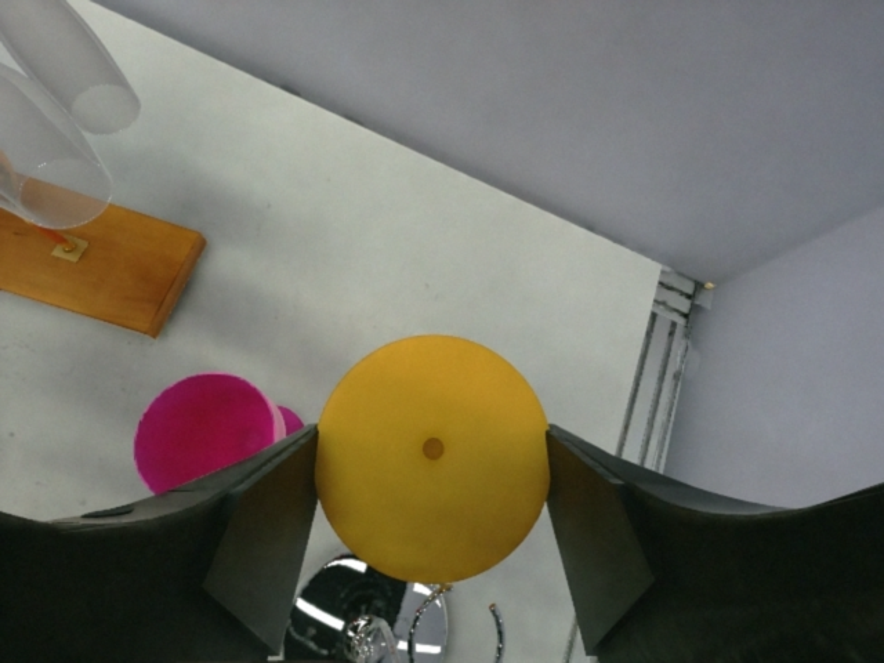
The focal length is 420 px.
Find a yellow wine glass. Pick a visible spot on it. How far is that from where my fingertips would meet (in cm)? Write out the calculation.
Where the fingertips would meet: pixel (432, 420), depth ≈ 14.1 cm
Yellow wine glass: pixel (444, 491), depth ≈ 13.2 cm
Ahead = object depth - fingertip depth = 13.2 - 14.1 = -0.9 cm
Right of the fingertips ≈ 0.4 cm
Down from the fingertips ≈ 2.0 cm
Distance = √(ahead² + right² + down²) = √((-0.9)² + 0.4² + 2.0²) = 2.2 cm
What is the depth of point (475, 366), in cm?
14.2
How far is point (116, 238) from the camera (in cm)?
43.7
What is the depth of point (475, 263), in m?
0.518
